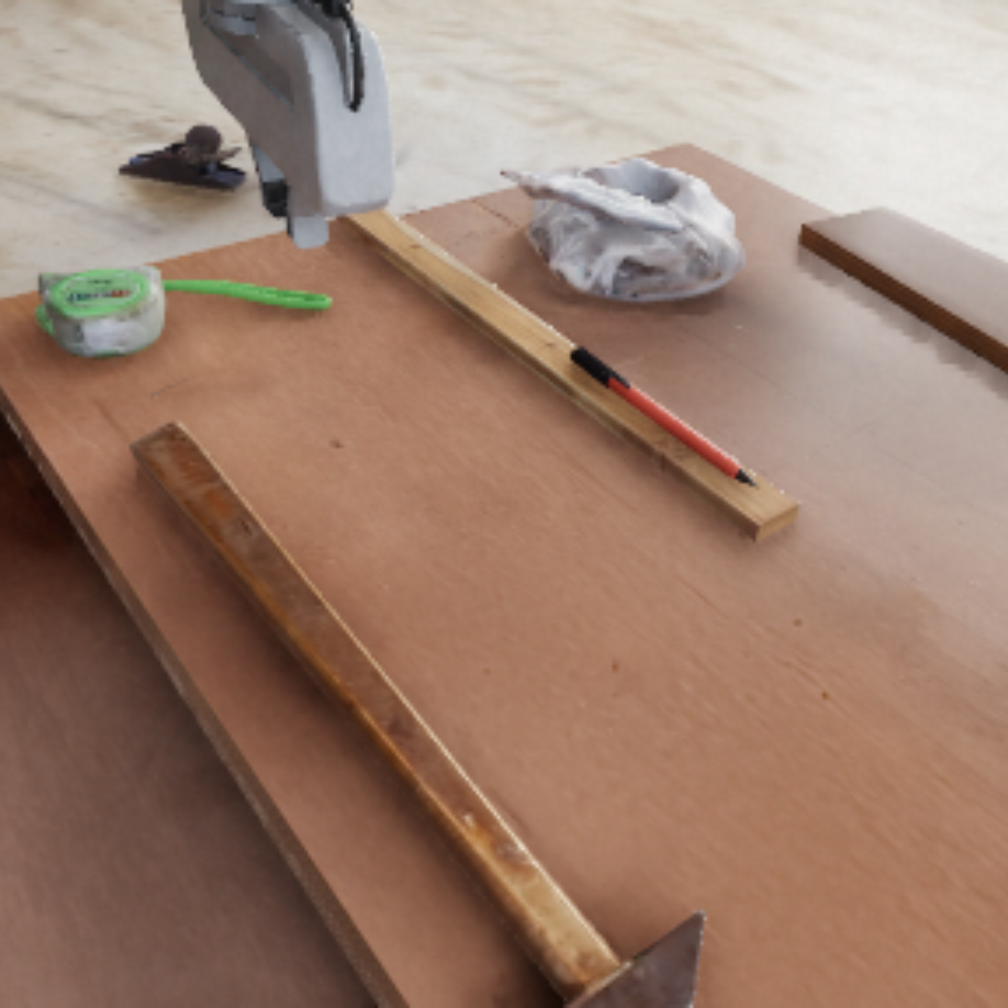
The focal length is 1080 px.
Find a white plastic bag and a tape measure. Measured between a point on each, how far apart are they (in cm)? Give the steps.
White plastic bag: at (659, 211), depth ≈ 78.7 cm
Tape measure: at (78, 306), depth ≈ 61.3 cm
Gap in the image plane ≈ 36.3 cm
Depth gap = 78.7 - 61.3 = 17.4 cm
Straight-line distance = √(gap in the image plane² + depth gap²) = √(36.3² + 17.4²) = 40.3 cm
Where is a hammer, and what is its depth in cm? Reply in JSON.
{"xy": [575, 964], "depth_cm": 33.9}
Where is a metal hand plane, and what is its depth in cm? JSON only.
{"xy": [211, 173], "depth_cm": 113.7}
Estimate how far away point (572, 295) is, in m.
0.803
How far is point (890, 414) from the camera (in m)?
0.699
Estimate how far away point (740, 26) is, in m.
1.728
